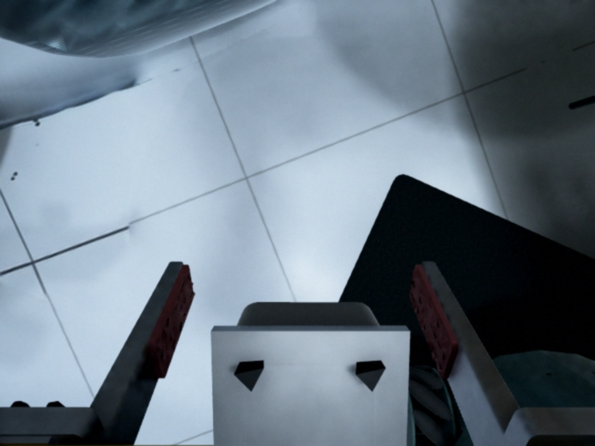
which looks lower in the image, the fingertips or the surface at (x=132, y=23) The fingertips.
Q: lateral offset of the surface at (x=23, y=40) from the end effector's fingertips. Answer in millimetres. Left by 273 mm.
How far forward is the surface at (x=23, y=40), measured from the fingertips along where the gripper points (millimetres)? About 292 mm.
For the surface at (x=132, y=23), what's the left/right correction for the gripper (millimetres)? Left by 182 mm.
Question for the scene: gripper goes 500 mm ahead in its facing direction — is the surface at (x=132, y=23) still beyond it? No.
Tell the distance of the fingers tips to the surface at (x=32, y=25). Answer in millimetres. About 386 mm.
